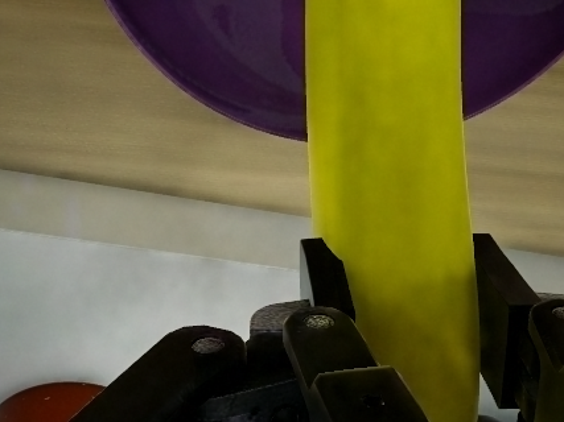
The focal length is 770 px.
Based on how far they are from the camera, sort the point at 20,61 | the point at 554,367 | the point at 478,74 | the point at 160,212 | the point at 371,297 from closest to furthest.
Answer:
the point at 554,367, the point at 371,297, the point at 478,74, the point at 20,61, the point at 160,212

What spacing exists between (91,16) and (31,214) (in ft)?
0.264

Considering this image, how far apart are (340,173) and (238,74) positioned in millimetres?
98

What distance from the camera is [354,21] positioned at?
6.37 inches

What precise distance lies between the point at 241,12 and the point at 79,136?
3.80 inches

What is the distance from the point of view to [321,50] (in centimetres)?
17.4

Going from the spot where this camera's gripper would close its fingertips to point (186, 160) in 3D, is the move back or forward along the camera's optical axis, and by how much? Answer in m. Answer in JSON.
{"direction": "forward", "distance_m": 0.152}

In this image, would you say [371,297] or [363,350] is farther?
[371,297]

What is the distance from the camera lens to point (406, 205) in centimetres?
15.7

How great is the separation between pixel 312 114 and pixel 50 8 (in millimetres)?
146

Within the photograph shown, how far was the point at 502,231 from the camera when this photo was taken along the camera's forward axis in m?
0.359

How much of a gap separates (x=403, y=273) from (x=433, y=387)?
0.022 metres

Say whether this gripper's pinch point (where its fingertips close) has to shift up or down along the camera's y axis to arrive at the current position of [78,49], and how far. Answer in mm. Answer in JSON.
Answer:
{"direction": "up", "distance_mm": 76}

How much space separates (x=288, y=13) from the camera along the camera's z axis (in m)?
0.266

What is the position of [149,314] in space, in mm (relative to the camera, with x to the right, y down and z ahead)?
(-56, 44, 325)

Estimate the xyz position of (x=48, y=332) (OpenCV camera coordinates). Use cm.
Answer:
(-9.9, 5.2, 32.8)

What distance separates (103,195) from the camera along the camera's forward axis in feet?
1.059

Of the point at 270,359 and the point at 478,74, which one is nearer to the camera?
the point at 270,359

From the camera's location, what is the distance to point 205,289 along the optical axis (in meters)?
0.317

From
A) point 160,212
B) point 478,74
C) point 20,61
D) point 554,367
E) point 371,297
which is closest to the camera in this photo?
point 554,367

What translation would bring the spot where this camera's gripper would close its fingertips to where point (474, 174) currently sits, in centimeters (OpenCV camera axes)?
(6.0, -3.1, 16.4)

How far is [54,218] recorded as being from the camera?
30.5 cm

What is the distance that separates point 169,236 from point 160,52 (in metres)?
0.103

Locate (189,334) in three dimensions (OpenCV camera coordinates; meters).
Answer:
(-0.015, 0.020, 0.123)

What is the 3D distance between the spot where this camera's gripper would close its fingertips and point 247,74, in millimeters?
103

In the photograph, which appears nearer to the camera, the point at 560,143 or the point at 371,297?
the point at 371,297

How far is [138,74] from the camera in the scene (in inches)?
11.80
